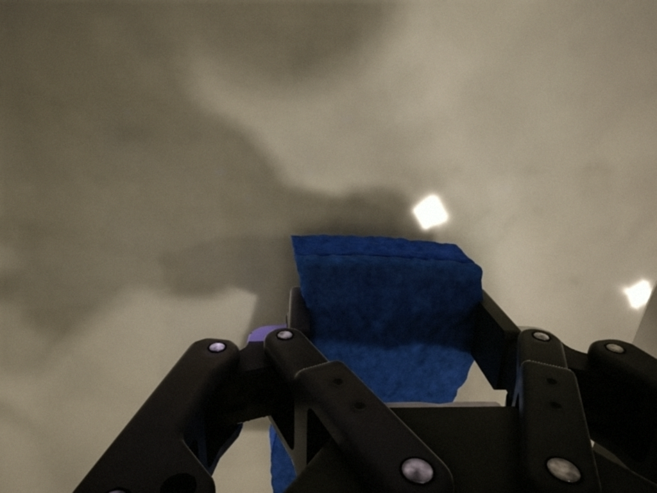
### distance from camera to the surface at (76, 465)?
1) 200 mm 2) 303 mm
1

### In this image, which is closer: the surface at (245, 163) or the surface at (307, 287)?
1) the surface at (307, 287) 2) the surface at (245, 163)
1

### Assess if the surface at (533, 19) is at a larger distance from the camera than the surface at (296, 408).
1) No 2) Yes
2

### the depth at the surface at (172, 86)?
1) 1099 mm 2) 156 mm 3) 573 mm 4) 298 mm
2

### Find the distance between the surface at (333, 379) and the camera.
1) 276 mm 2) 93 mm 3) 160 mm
2

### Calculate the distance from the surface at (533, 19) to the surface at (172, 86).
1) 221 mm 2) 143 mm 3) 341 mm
2

